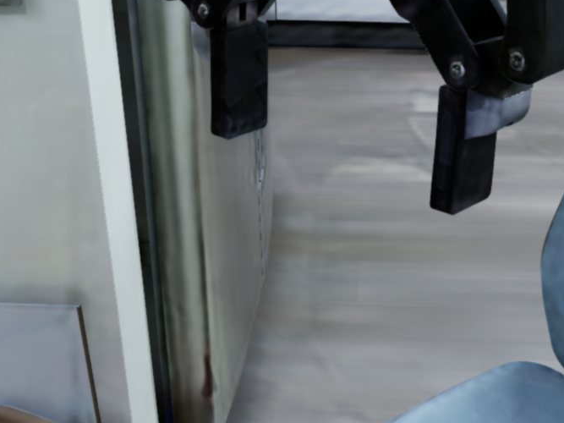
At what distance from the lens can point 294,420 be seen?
195.0 cm

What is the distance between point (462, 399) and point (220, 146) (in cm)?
69.4

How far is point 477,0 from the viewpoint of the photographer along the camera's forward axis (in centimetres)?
31.9

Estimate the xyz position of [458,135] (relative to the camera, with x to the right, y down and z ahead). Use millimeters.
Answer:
(50, -21, 315)

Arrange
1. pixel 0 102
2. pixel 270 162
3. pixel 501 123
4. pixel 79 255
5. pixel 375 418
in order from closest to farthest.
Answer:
pixel 501 123 < pixel 0 102 < pixel 79 255 < pixel 375 418 < pixel 270 162

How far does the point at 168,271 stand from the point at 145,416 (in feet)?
0.692

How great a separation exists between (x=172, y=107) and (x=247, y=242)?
19.41 inches

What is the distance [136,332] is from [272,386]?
58.0 centimetres

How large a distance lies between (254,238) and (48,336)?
65.8 cm

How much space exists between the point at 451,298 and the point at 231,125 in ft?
6.231

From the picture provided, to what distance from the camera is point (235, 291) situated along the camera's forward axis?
1.847 metres

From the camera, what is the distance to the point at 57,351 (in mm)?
1429

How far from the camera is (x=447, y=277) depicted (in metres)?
2.297

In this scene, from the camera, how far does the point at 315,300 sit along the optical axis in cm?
223.9

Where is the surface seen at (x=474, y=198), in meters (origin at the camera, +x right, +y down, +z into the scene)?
(0.057, -0.004, 0.332)

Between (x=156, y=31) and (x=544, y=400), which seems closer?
(x=544, y=400)

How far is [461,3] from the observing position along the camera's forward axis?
31.4 cm

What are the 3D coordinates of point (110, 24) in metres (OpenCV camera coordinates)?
(-0.201, -0.218, 1.308)

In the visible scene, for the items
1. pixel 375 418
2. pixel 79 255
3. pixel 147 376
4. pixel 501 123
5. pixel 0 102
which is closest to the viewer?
pixel 501 123

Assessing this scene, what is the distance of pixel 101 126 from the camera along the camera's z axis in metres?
1.281

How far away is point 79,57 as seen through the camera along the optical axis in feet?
3.947

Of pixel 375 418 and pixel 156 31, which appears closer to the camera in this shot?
pixel 156 31

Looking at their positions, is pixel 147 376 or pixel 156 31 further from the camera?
pixel 147 376
